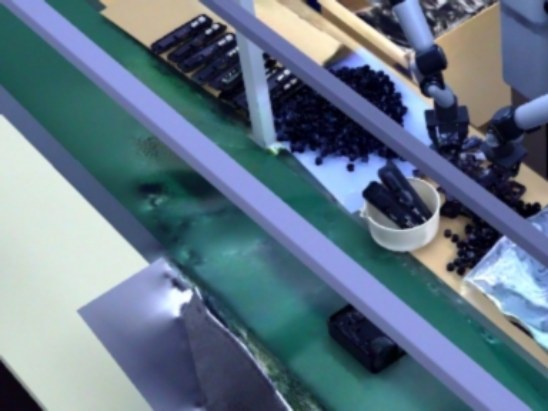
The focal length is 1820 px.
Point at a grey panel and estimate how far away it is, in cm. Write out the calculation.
Pixel: (209, 337)
Edge pixels: (198, 381), (246, 346)
Size in the image = √((246 − 198)² + (381 − 346)²) = 59 px
Actual size ≈ 13.7 cm
Depth = focal length × actual size ÷ size in the image = 1820 × 13.7 ÷ 59 = 422.6 cm
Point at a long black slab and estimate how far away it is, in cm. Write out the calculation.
Pixel: (387, 174)
Edge pixels: (383, 166), (423, 219)
Size in the image = √((423 − 383)² + (219 − 166)²) = 66 px
Actual size ≈ 15.8 cm
Depth = focal length × actual size ÷ size in the image = 1820 × 15.8 ÷ 66 = 435.7 cm
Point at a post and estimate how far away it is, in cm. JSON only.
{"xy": [261, 123], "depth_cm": 448.5}
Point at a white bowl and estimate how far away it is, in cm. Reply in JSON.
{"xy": [398, 241], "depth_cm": 422.7}
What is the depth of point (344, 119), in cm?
453.0
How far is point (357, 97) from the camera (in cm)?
303.2
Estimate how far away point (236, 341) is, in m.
4.10
